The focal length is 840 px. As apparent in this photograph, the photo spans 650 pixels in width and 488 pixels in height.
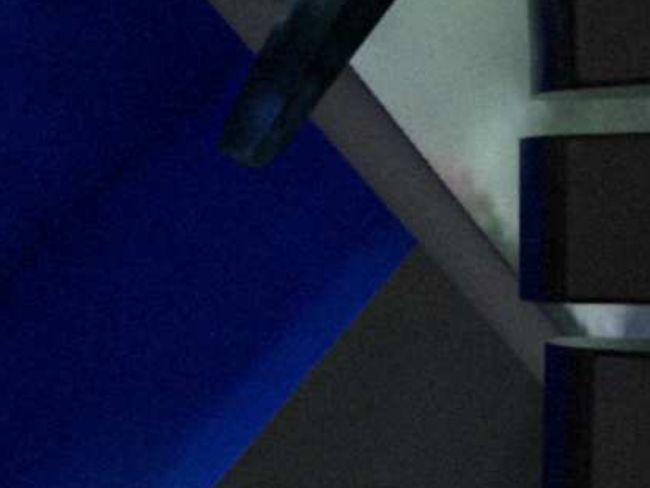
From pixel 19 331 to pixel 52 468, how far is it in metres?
0.105

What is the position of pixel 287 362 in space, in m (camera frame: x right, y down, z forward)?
(-0.012, 0.039, 0.279)

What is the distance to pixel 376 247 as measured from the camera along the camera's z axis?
0.964 ft

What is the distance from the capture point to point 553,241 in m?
0.140

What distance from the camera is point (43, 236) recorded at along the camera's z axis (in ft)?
1.441

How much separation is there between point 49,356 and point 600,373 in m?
0.269

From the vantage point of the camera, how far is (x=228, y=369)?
28.0 centimetres

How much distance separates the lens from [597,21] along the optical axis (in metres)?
0.130

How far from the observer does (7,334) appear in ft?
1.264

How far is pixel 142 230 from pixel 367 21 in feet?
0.850

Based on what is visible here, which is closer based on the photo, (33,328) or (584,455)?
(584,455)

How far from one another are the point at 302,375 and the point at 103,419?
72 millimetres

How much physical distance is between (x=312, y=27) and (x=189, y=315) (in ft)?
0.625

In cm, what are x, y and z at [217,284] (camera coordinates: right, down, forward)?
(-4.0, 1.5, 32.2)

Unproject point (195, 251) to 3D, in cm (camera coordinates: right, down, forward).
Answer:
(-5.2, 0.3, 35.0)

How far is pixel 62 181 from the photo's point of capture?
0.443 meters

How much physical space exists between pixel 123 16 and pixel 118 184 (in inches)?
3.49

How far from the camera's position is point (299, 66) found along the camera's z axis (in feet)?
0.469

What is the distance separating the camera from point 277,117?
144 mm
